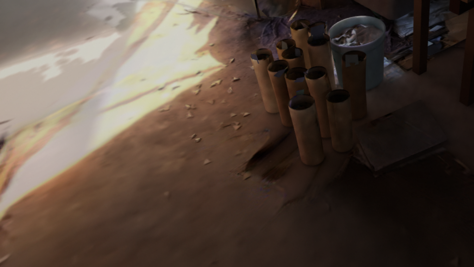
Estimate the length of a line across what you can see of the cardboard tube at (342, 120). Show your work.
Actual size ≈ 11.7 cm
Endpoints: (329, 122), (351, 119)
Apparent size = √((351 - 329)² + (122 - 119)²) = 22 px
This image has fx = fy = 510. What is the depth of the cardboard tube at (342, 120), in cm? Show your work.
Depth = focal length × actual size / apparent size = 510 × 11.7 / 22 = 271.2 cm
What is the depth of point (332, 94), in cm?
264.7
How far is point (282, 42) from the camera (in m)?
2.95
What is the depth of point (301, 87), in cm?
272.0
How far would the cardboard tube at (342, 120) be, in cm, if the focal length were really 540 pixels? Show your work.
Depth = focal length × actual size / apparent size = 540 × 11.7 / 22 = 287.2 cm
